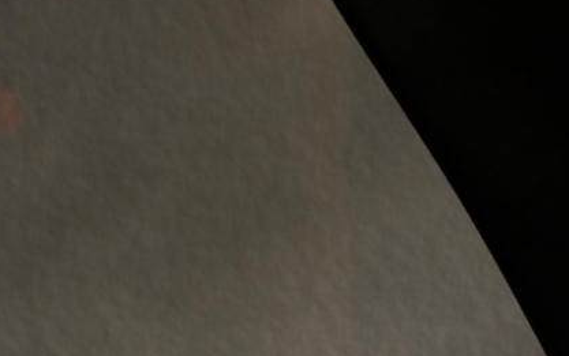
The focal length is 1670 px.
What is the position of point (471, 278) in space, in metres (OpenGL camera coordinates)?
(0.019, -0.010, -0.168)

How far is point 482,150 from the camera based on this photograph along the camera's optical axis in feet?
0.558

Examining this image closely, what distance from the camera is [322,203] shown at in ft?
0.554

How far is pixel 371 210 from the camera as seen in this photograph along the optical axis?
168 millimetres

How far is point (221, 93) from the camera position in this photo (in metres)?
0.169

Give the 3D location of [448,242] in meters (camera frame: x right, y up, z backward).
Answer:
(0.017, -0.006, -0.168)

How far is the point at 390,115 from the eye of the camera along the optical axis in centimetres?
16.8

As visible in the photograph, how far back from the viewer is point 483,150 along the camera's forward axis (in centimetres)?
17.0

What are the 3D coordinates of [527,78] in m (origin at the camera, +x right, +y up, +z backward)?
(0.025, 0.010, -0.169)

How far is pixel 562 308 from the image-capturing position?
0.171 meters

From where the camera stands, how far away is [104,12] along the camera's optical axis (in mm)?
169

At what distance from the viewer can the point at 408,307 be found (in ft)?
0.554
